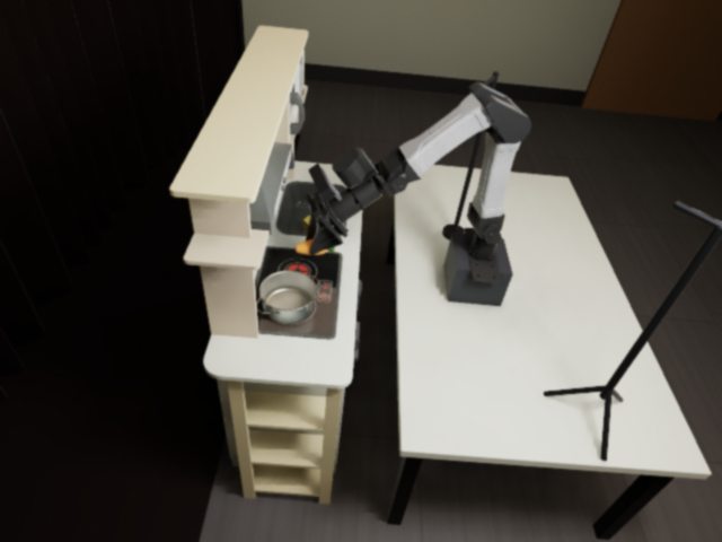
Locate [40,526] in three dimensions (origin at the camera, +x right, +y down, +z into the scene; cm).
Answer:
(-78.5, 62.5, 127.4)

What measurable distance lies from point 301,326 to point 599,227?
6.067ft

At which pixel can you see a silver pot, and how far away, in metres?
(295, 293), 1.164 metres

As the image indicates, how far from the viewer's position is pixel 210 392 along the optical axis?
159.3cm

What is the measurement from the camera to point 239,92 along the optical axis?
0.991m

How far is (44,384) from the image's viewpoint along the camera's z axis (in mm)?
1564

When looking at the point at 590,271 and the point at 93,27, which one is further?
the point at 93,27

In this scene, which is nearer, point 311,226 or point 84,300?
point 311,226

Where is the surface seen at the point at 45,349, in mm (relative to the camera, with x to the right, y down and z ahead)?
(-1003, 249, 1656)

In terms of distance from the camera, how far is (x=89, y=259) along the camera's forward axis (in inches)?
76.80

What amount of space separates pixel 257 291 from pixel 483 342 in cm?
55.3

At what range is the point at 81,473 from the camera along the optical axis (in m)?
1.377

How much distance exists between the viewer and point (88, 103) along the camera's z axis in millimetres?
1872

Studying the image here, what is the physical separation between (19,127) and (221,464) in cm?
115.7

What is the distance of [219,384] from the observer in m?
1.177

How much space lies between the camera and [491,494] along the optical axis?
56.65 inches

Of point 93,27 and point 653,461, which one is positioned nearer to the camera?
point 653,461

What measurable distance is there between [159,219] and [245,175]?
1555 millimetres
